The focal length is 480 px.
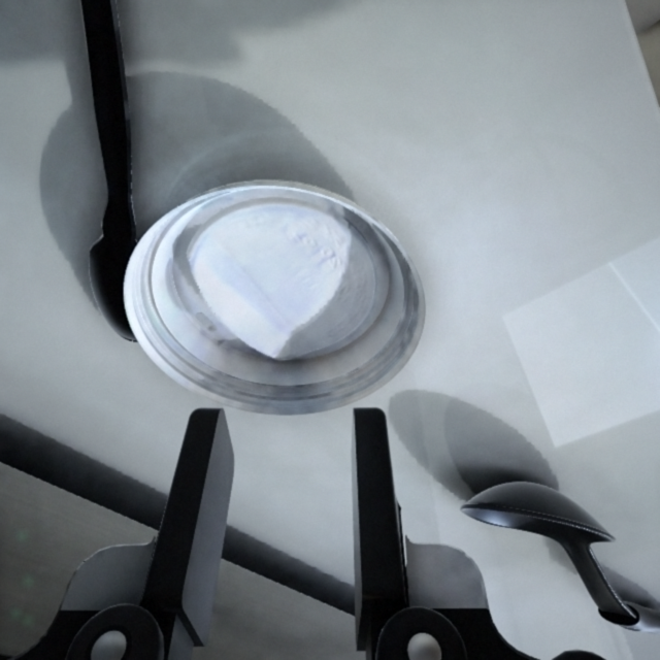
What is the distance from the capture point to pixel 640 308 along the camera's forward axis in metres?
0.17

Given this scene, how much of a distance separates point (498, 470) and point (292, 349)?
0.14m

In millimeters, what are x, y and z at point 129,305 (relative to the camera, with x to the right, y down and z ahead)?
(-62, -7, 147)

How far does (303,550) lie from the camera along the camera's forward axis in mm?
312

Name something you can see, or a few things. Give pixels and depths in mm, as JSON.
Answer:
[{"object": "black spoon", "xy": [101, 30], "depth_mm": 109}, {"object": "small round container", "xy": [320, 336], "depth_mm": 179}]

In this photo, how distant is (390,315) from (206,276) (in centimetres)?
6.4

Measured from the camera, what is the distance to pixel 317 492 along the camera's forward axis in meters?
0.26

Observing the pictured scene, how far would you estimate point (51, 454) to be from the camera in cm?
23.8

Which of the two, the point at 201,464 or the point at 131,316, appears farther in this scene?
the point at 131,316

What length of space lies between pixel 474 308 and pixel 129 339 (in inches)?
5.08

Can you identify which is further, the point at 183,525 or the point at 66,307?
the point at 66,307

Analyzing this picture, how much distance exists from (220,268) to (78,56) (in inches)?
2.62

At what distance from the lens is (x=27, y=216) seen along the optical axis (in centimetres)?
14.9

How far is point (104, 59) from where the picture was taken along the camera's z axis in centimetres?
11.3

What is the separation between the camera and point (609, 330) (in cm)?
17.9

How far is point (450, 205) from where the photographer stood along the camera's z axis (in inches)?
5.71

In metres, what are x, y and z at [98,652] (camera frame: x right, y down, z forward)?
(-0.030, 0.042, 0.061)
